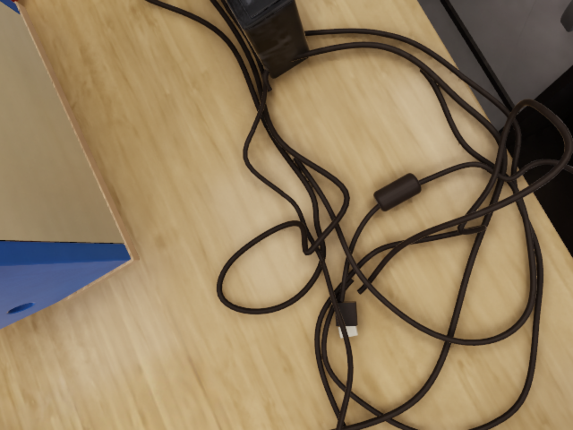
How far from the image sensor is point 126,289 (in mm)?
292

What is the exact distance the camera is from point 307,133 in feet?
0.89

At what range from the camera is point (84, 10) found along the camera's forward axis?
0.32 meters

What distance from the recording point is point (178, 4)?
0.30 m

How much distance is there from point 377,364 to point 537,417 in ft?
0.33

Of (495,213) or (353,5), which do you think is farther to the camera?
(353,5)

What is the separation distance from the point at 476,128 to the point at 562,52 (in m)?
0.23

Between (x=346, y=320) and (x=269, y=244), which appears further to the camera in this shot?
(x=269, y=244)

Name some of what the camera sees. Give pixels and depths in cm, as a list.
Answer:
- black cables (568, 152): 18.0 cm
- long black box (262, 21): 21.8 cm

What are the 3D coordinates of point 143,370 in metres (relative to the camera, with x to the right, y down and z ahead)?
(-0.105, 0.115, 0.283)

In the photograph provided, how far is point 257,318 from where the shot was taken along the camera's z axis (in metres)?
0.27

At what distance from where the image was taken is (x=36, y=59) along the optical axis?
310 mm

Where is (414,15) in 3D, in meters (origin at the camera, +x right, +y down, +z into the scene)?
(0.093, -0.144, 0.263)

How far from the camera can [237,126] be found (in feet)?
0.93

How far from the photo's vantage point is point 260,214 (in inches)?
10.81

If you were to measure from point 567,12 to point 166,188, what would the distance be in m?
0.37

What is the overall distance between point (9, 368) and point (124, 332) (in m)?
0.10
